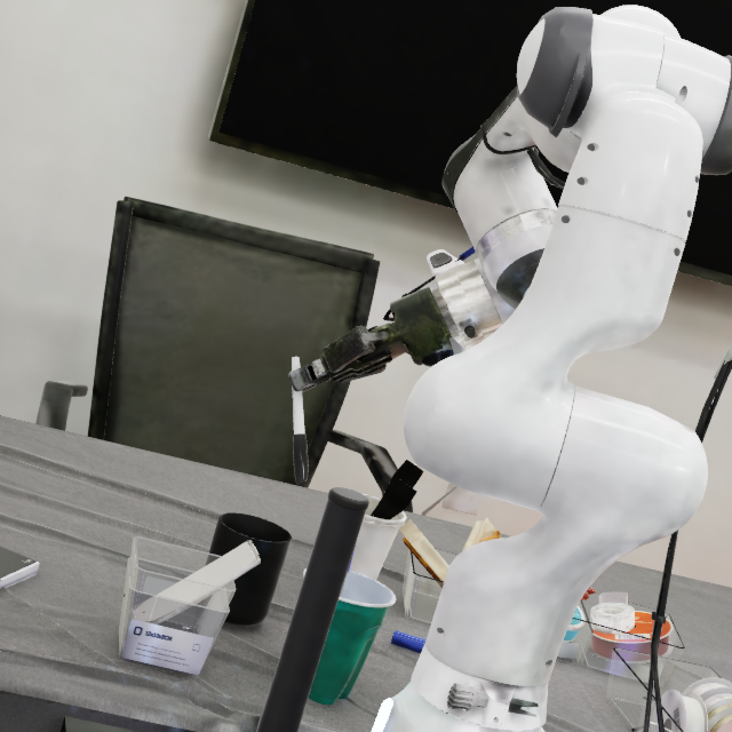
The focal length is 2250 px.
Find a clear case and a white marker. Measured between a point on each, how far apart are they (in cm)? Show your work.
Clear case: pixel (177, 650), depth ≈ 223.3 cm
White marker: pixel (297, 445), depth ≈ 239.8 cm
Offset across the image ≈ 22.8 cm
Depth offset = 239.8 - 223.3 = 16.5 cm
Total distance = √(offset across the image² + depth offset²) = √(22.8² + 16.5²) = 28.1 cm
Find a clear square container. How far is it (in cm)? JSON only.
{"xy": [159, 577], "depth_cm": 220.4}
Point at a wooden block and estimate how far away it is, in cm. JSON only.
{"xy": [422, 548], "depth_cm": 263.1}
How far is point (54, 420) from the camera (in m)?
3.420
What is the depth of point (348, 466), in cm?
431.5
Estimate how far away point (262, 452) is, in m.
3.728
